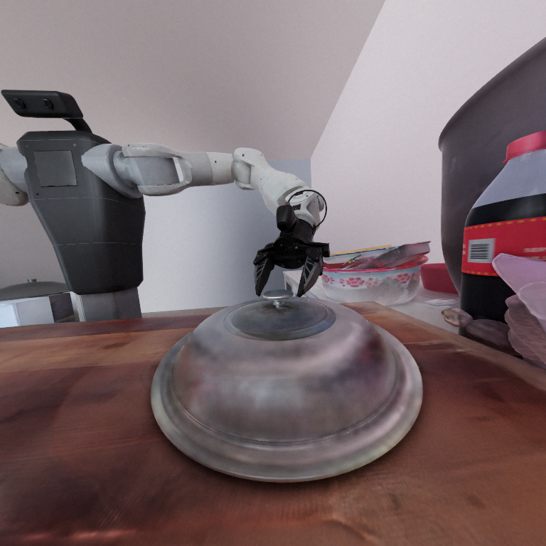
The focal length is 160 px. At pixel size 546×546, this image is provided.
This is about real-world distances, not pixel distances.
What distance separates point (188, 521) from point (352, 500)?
0.304 ft

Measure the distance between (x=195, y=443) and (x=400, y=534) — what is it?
13.0cm

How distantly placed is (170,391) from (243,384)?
0.095 metres

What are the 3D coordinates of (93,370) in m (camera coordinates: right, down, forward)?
(-0.249, 0.135, 0.224)

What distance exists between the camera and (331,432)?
0.402 feet

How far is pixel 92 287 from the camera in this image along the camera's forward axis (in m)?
0.450

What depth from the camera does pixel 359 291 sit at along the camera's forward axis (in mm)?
581

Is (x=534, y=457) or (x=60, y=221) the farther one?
(x=60, y=221)

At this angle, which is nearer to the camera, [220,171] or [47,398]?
[47,398]

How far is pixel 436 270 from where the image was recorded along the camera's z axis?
2.230 feet

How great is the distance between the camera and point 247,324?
22.1cm

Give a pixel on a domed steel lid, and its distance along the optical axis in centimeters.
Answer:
(259, 390), 13.6 centimeters

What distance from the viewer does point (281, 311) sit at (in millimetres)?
247

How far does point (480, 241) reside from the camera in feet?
0.792

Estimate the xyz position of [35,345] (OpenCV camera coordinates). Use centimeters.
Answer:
(-45.9, 13.9, 31.3)

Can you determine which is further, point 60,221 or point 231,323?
point 60,221

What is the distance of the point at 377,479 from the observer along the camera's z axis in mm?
101

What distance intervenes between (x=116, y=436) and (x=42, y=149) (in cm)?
66.1
